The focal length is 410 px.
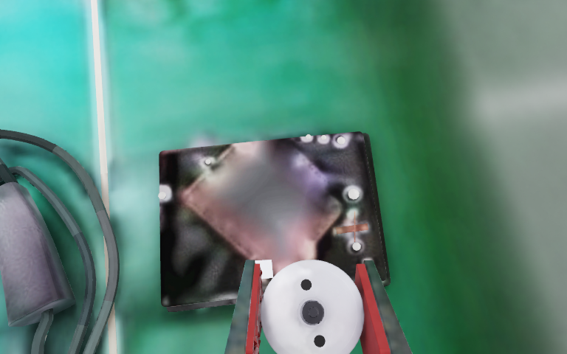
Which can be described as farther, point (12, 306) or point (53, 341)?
point (53, 341)

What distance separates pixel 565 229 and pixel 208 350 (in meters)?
0.242

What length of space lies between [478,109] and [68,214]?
0.950 feet

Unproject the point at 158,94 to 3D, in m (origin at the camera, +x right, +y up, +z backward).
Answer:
(-0.091, 0.060, -0.298)

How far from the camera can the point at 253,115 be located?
0.293 meters

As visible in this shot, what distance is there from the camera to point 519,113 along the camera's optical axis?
0.961 feet

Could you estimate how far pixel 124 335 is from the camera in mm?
250

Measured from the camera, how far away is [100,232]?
269 millimetres

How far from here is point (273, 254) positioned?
0.250 meters

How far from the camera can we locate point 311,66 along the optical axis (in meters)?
0.304

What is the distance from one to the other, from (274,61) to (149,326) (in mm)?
200

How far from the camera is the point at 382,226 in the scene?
0.265 m

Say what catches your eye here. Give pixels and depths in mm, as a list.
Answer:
- power adapter [40, 269]: 233 mm

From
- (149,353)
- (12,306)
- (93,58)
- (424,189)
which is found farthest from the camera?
(93,58)

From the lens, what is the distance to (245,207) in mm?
258

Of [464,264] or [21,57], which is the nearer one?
[464,264]

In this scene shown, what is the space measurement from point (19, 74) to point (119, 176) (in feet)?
0.374

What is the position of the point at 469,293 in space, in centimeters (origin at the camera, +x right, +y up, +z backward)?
(11.7, -7.3, -25.7)
